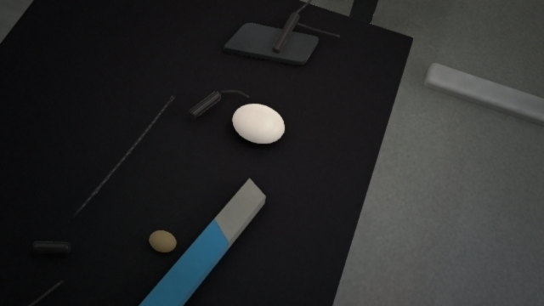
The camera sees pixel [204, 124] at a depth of 68.4 centimetres.
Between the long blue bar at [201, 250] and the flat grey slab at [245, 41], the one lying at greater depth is the flat grey slab.
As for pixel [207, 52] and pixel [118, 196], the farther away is pixel [207, 52].
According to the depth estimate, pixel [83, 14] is 74.5 centimetres from the camera.
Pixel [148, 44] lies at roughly 73.1 centimetres from the camera.
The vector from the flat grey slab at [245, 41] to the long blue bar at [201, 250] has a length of 26.3 centimetres.
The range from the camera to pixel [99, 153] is 65.3 centimetres.
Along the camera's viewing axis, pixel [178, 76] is 71.2 centimetres out.
